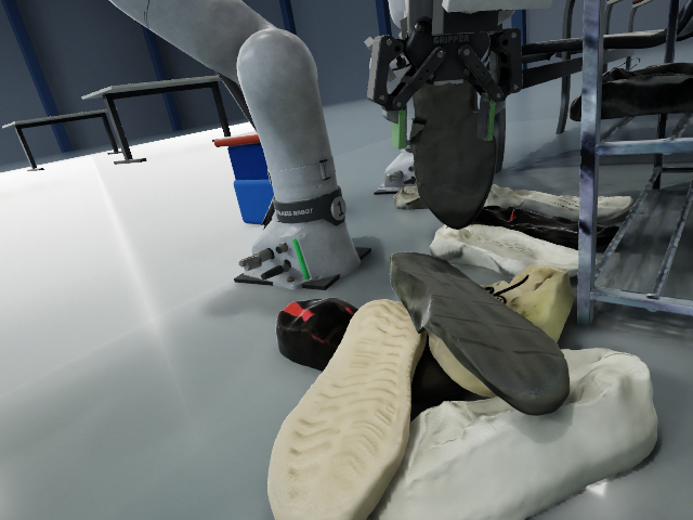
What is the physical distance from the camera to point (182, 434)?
0.434 metres

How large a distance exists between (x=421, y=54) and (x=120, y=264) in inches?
35.81

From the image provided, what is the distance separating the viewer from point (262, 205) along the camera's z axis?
111.2 cm

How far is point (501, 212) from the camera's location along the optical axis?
2.577 ft

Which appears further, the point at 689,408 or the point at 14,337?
the point at 14,337

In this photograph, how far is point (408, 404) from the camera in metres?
0.349

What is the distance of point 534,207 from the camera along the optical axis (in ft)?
2.719

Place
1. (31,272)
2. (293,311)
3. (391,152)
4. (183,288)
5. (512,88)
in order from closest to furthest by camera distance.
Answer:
(512,88) → (293,311) → (183,288) → (31,272) → (391,152)

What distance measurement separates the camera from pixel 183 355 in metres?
0.582

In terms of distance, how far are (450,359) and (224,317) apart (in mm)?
396

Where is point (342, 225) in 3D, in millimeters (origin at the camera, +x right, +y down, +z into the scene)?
(-7, -59, 746)

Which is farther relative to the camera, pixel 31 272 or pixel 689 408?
pixel 31 272

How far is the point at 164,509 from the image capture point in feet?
1.159

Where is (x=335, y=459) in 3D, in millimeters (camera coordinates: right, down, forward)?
(-8, 145, 313)

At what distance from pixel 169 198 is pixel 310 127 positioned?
4.656ft

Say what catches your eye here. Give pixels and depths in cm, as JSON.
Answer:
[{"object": "dark shoe", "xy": [544, 371], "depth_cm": 31.4}, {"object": "beige upturned shoe", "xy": [327, 473], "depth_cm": 30.7}, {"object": "metal shoe rack", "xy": [585, 309], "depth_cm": 48.3}]

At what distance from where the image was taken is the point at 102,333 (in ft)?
2.280

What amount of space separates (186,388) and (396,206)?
2.336ft
